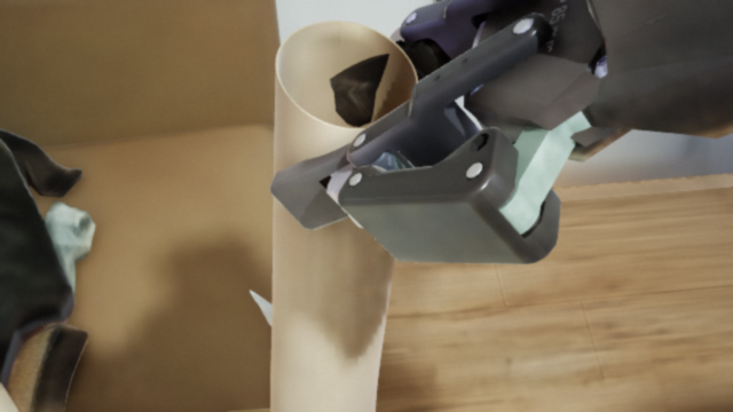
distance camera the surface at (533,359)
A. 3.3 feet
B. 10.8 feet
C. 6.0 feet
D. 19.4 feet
C
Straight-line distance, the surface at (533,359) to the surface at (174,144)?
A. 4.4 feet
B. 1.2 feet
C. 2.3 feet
C
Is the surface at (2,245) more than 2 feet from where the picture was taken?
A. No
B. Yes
B
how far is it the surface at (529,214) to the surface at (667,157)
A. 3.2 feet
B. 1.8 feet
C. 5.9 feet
C
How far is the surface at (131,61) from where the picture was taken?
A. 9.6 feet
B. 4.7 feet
B
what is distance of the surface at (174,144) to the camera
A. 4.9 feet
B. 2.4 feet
A
